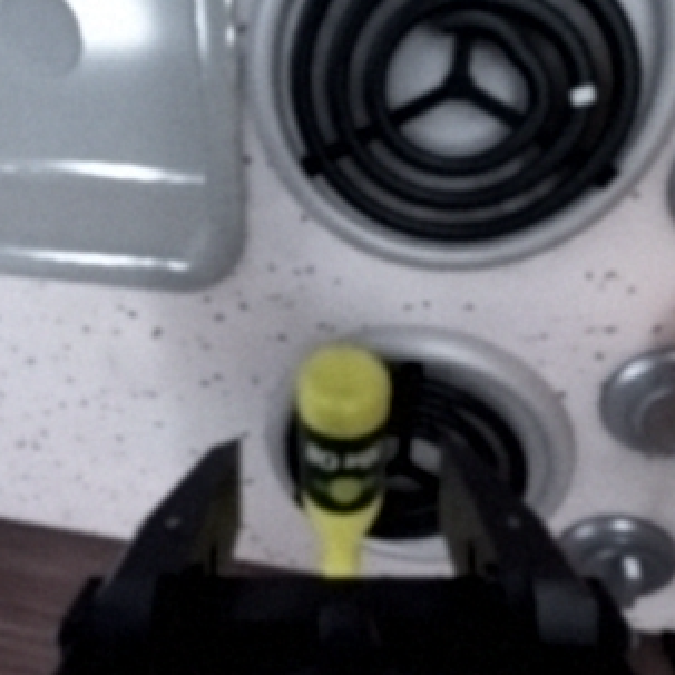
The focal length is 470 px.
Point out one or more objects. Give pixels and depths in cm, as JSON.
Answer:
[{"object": "yellow bottle", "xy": [339, 419], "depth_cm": 16.6}]

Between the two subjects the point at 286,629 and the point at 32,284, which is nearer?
the point at 286,629

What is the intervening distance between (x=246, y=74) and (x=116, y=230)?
0.105m

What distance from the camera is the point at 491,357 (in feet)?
0.636

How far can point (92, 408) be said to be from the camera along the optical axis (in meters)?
0.256

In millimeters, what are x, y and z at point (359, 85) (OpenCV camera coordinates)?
(7, -86, 135)

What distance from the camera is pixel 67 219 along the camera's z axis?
21.2 centimetres

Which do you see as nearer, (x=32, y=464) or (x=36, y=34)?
(x=36, y=34)

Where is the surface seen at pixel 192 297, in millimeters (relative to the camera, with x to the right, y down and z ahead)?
(-63, -25, 203)

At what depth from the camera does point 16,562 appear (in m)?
0.308

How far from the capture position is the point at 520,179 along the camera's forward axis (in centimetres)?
13.8

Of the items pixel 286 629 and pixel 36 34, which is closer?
pixel 286 629

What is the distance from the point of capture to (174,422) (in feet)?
0.830

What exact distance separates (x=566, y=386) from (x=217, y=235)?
155mm

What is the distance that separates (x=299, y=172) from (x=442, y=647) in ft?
0.410

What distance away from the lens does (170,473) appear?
27.8 cm

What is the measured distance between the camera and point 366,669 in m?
0.082

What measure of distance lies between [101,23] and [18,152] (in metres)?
0.093
